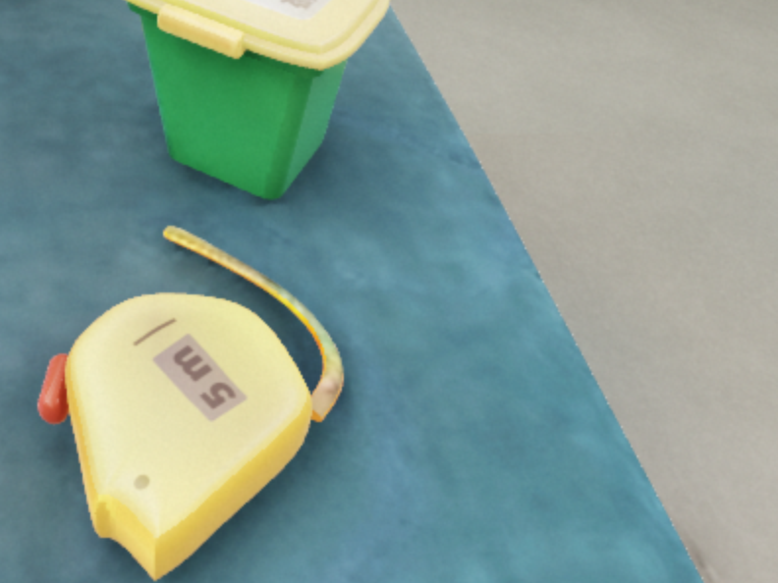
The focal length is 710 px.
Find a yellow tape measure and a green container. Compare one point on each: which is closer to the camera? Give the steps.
Yellow tape measure: pixel (195, 373), depth ≈ 20.6 cm
Green container: pixel (264, 4), depth ≈ 25.3 cm
Depths: 20.6 < 25.3
Closer to the camera: yellow tape measure
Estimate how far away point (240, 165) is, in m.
0.30
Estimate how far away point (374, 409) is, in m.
0.25
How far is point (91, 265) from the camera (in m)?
0.27
